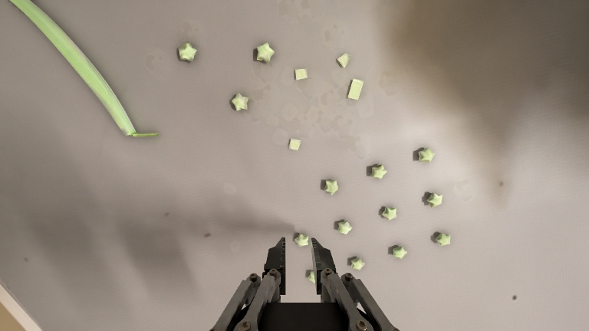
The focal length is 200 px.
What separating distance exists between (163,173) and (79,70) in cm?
11.1

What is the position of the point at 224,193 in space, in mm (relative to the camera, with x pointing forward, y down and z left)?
(212, 30, 76)

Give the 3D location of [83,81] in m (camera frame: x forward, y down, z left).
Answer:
(0.186, -0.079, 0.200)

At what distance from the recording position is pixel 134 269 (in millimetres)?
234

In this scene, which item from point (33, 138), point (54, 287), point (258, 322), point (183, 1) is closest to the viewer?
point (258, 322)

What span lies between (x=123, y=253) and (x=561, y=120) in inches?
19.17

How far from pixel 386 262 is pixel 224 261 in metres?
0.192

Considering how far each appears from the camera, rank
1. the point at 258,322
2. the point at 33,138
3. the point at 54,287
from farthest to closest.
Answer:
the point at 54,287 → the point at 33,138 → the point at 258,322

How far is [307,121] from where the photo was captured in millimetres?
194

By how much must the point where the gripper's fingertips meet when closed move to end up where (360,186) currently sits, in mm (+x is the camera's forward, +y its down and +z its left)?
(9, -53, -67)

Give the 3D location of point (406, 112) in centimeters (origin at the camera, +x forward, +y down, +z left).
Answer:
(19.2, -5.2, -10.9)

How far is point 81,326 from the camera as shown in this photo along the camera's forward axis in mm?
254

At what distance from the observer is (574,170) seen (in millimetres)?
205

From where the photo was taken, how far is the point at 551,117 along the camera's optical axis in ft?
0.633

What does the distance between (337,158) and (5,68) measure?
1.064 feet

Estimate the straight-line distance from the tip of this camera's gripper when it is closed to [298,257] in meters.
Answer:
0.044

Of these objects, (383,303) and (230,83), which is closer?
(230,83)

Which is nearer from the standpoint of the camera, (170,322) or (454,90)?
(454,90)

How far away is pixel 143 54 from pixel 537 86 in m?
0.370

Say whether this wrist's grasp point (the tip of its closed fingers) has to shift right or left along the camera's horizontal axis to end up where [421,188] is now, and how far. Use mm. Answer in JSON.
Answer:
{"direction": "right", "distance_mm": 132}

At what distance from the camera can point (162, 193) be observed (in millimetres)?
212

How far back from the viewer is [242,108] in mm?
185

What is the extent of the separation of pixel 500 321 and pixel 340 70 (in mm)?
370

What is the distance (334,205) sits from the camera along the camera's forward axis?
8.46 inches

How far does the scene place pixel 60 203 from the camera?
0.214 m

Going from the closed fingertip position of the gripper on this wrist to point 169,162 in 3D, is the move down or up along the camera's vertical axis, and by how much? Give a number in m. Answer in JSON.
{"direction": "up", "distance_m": 0.079}
